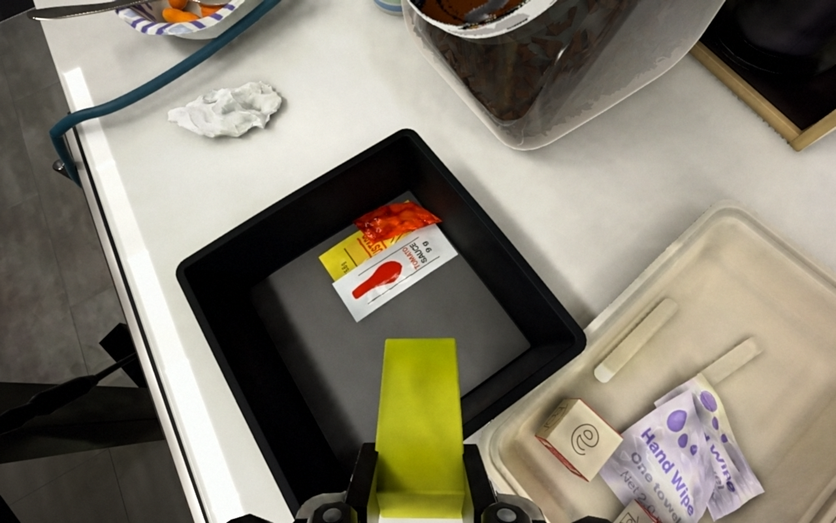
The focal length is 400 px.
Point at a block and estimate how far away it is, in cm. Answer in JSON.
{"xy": [580, 440], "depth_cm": 21.2}
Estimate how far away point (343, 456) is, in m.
0.243
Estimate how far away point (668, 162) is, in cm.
29.8
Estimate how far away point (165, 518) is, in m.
1.002
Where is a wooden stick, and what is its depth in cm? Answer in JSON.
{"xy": [643, 329], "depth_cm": 25.5}
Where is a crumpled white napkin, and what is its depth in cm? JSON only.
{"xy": [255, 101], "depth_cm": 32.7}
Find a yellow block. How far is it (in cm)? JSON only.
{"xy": [413, 376], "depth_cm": 15.3}
